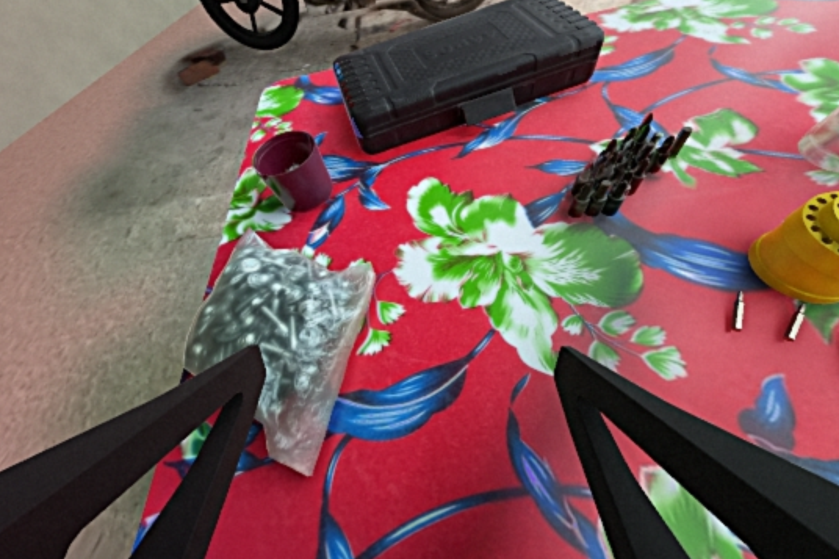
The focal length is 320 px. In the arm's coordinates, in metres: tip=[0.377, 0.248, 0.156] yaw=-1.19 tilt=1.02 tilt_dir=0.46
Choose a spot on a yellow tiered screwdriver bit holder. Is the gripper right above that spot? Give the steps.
Yellow tiered screwdriver bit holder: pixel (824, 265)
Spot straight below the gripper: (432, 398)
Error right in the image ~ 0.208 m
Error up in the image ~ 0.058 m
Image right, in the arm's axes = (cos(yaw), sin(yaw)) = (cos(-1.19), sin(-1.19)) = (0.372, -0.928)
Image up, in the arm's axes = (-sin(yaw), cos(yaw)) = (0.928, 0.372)
Move = error right * image right + error up * image up = 0.208 * (0.372, -0.928) + 0.058 * (0.928, 0.372) = (0.131, -0.171) m
Target = tip + move = (0.377, 0.248) + (0.131, -0.171) = (0.508, 0.077) m
Distance to move = sqrt(0.131**2 + (-0.171)**2) = 0.215 m
Lined up (within 0.02 m)? 0.215 >= 0.02, so no
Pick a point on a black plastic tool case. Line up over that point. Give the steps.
Black plastic tool case: pixel (514, 52)
Spot straight below the gripper: (432, 398)
Error right in the image ~ 0.091 m
Error up in the image ~ 0.286 m
Image right, in the arm's axes = (cos(yaw), sin(yaw)) = (cos(-1.19), sin(-1.19)) = (0.372, -0.928)
Image up, in the arm's axes = (-sin(yaw), cos(yaw)) = (0.928, 0.372)
Move = error right * image right + error up * image up = 0.091 * (0.372, -0.928) + 0.286 * (0.928, 0.372) = (0.299, 0.022) m
Target = tip + move = (0.377, 0.248) + (0.299, 0.022) = (0.676, 0.270) m
Distance to move = sqrt(0.299**2 + 0.022**2) = 0.300 m
Already lined up (within 0.02 m)? 0.300 >= 0.02, so no
